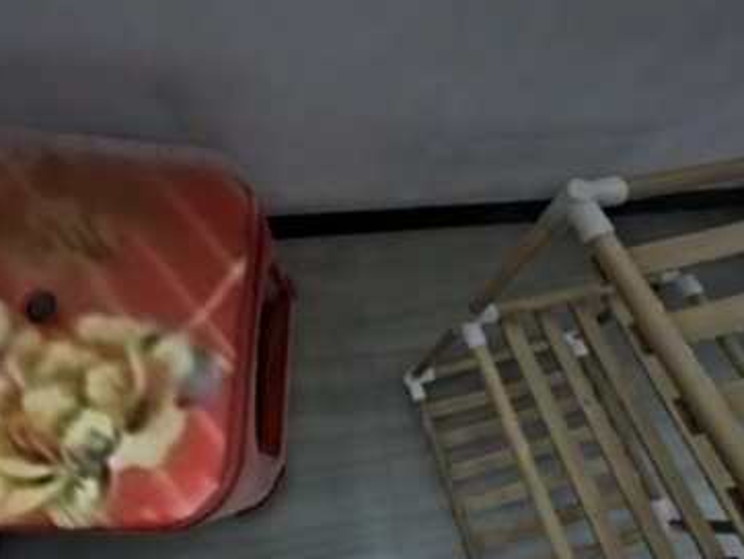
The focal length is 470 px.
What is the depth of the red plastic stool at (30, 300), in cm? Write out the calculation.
Physical size ≈ 30.0 cm
Opposite edges: (17, 532), (41, 132)
Apparent size = √((41 - 17)² + (532 - 132)²) = 401 px
Depth = focal length × physical size / apparent size = 470 × 30.0 / 401 = 35.2 cm
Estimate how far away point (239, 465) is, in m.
0.37
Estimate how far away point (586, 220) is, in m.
0.33
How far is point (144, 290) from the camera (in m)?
0.36
